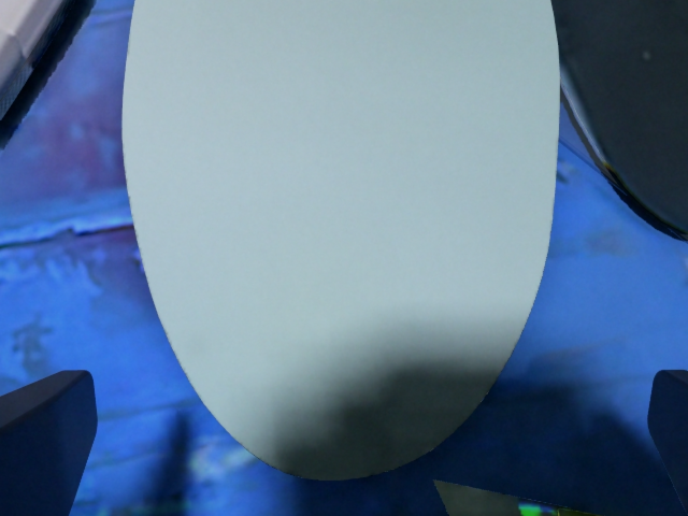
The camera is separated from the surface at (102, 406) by 15.4 cm.
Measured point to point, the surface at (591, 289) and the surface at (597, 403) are 2.6 cm apart.
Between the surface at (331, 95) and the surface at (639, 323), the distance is 8.6 cm.
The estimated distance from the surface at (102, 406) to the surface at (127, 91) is 6.8 cm.
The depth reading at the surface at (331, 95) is 14.3 cm.
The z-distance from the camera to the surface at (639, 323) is 15.9 cm.
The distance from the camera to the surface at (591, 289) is 15.9 cm.
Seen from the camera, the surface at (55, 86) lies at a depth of 16.2 cm.
